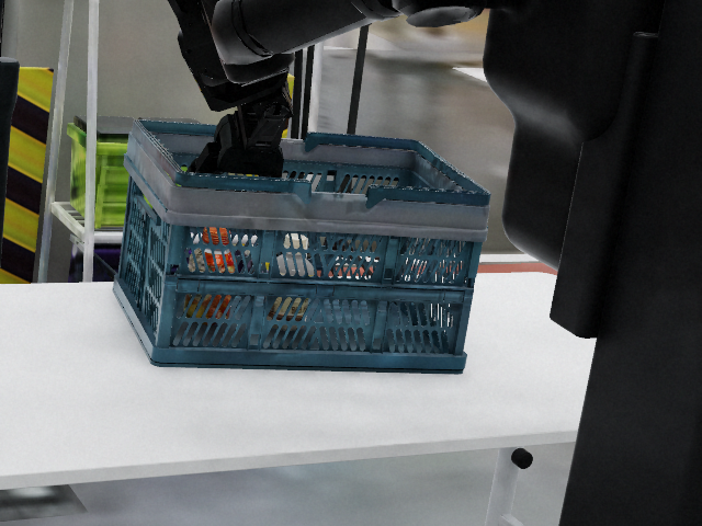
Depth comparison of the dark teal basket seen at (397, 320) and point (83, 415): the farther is the dark teal basket seen at (397, 320).
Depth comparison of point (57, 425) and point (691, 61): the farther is point (57, 425).
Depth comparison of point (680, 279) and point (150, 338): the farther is point (150, 338).
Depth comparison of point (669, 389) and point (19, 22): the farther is point (19, 22).
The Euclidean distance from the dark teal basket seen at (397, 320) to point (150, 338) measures 0.43 meters.
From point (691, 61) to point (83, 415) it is 0.88 meters.
